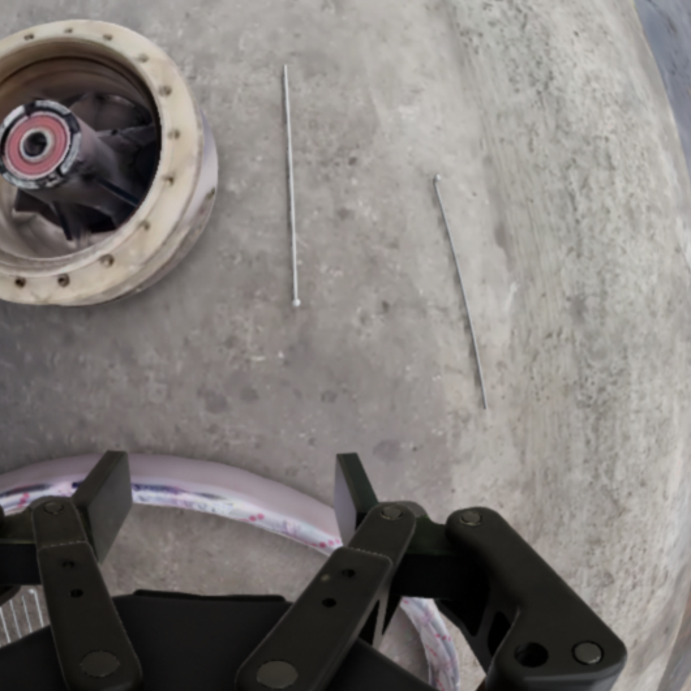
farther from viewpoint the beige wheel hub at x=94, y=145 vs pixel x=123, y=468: the beige wheel hub at x=94, y=145
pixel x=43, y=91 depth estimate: 21.4 cm
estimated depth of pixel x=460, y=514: 11.0 cm
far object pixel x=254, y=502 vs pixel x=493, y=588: pixel x=254, y=502
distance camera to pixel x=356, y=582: 8.0 cm
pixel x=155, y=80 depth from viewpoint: 19.2 cm
